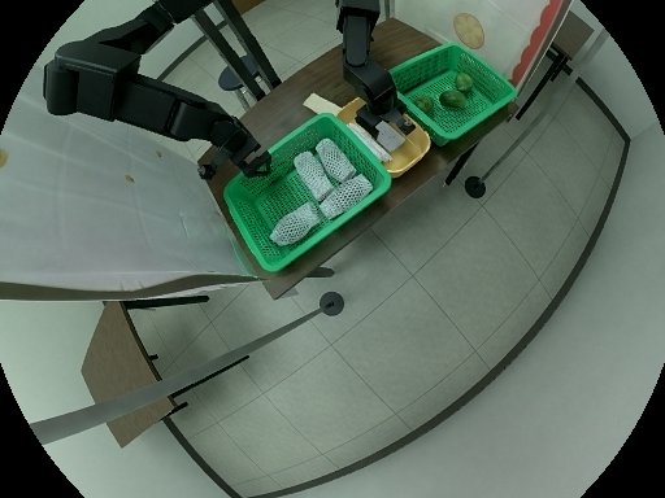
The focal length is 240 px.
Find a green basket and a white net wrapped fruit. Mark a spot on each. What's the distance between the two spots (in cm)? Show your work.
Green basket: pixel (439, 138), depth ≈ 52.4 cm
White net wrapped fruit: pixel (285, 226), depth ≈ 56.4 cm
Difference across the image ≈ 44.3 cm
Depth difference = 56.4 − 52.4 = 4.0 cm
Straight-line distance = √(difference across the image² + depth difference²) = √(44.3² + 4.0²) = 44.5 cm
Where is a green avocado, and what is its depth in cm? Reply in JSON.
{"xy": [450, 97], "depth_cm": 52.8}
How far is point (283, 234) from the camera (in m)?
0.565
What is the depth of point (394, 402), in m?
1.194
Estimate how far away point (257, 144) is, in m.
0.429
